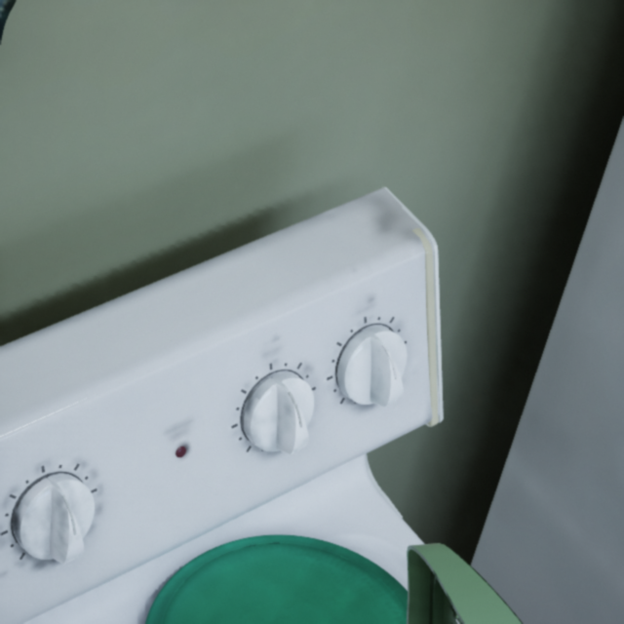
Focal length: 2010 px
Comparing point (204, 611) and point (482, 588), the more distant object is point (204, 611).
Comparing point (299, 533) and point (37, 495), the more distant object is point (299, 533).
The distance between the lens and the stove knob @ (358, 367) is 1.25 metres.
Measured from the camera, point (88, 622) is 1.32 metres away.
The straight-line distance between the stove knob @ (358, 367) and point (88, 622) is 0.25 metres.
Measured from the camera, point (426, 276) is 1.27 metres away.
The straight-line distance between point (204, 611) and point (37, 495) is 0.23 metres.
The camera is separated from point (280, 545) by 1.37 metres.
